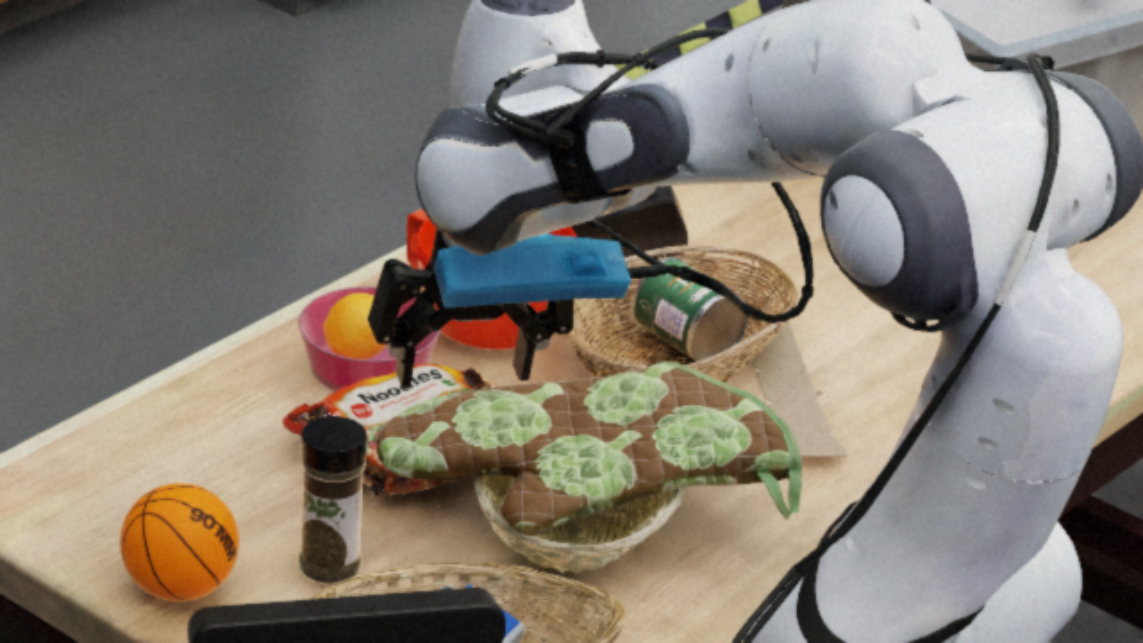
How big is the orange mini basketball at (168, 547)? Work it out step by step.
Actual size ≈ 8.7 cm
Endpoints: (126, 568), (231, 516)
Size in the image = √((231 − 126)² + (568 − 516)²) = 117 px
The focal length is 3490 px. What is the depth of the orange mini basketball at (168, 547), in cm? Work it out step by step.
Depth = focal length × actual size ÷ size in the image = 3490 × 8.7 ÷ 117 = 259.5 cm
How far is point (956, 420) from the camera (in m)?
2.096
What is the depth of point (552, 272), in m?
2.457
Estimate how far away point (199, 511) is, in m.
2.599
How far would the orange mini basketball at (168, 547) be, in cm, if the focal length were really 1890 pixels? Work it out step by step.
Depth = focal length × actual size ÷ size in the image = 1890 × 8.7 ÷ 117 = 140.5 cm
